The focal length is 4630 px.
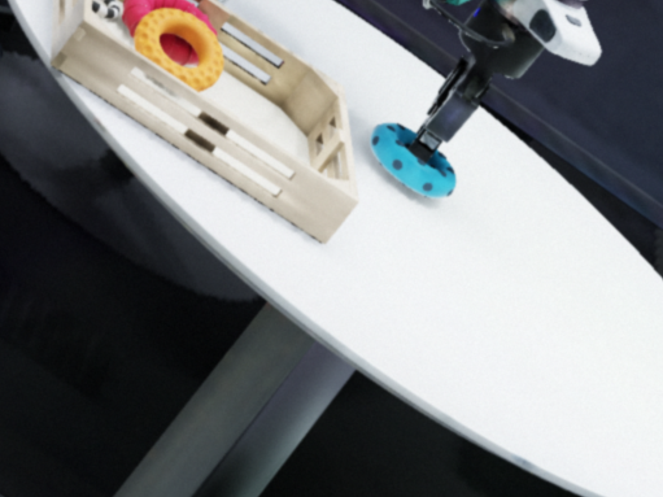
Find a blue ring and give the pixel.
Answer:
(439, 170)

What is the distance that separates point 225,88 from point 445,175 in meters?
0.250

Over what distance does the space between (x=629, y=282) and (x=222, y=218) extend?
2.478 feet

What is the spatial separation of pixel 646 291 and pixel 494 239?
0.253 m

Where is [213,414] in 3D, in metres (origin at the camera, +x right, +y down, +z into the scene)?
(-0.114, 0.160, 4.466)

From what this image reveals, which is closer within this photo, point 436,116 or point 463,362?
point 463,362

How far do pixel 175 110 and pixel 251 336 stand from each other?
1.373ft

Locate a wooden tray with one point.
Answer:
(229,130)

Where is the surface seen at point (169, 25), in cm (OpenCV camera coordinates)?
(-14.8, -20.4, 423.8)

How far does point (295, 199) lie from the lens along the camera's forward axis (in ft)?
13.546

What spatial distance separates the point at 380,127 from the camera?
14.600 ft

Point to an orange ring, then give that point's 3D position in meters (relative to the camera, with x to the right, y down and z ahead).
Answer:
(177, 22), at (-0.141, -0.207, 4.243)

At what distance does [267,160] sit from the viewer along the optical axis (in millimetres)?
4238

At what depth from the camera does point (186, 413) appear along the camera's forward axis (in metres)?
4.485

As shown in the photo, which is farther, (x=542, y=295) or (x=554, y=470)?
(x=542, y=295)

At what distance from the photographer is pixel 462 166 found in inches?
182.17

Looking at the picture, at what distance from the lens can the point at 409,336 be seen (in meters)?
4.100

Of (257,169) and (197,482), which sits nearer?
(257,169)

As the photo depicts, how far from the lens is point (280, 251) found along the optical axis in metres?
4.065

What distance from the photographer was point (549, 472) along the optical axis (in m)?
4.049
